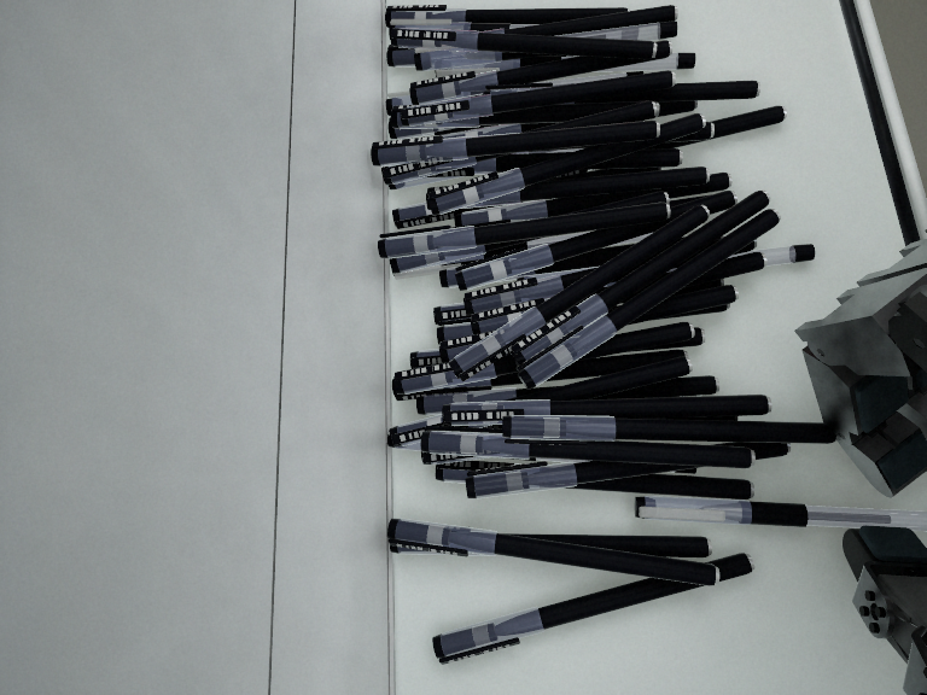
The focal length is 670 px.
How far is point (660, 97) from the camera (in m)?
0.366
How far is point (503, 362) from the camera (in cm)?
33.1
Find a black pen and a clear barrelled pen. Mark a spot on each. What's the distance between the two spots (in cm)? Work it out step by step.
Black pen: at (701, 403), depth ≈ 30.3 cm
Clear barrelled pen: at (762, 512), depth ≈ 30.3 cm
Offset across the image ≈ 5.7 cm
Depth offset = 30.3 - 30.3 = 0.0 cm
Total distance = sqrt(offset across the image^2 + depth offset^2) = sqrt(5.7^2 + 0.0^2) = 5.7 cm
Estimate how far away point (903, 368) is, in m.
0.213
